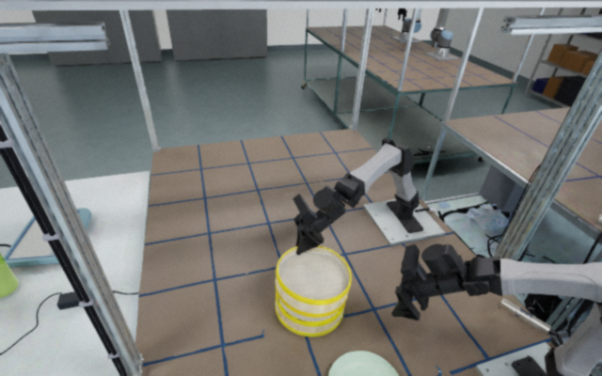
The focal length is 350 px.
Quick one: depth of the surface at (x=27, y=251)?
131.4 centimeters
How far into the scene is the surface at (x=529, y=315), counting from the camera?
108.0 centimeters
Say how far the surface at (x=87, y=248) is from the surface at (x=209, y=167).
109.9 centimeters
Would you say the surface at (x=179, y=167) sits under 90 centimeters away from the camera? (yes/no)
no
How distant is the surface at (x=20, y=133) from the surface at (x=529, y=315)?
134.2 centimeters
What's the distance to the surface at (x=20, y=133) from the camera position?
49.0 centimeters
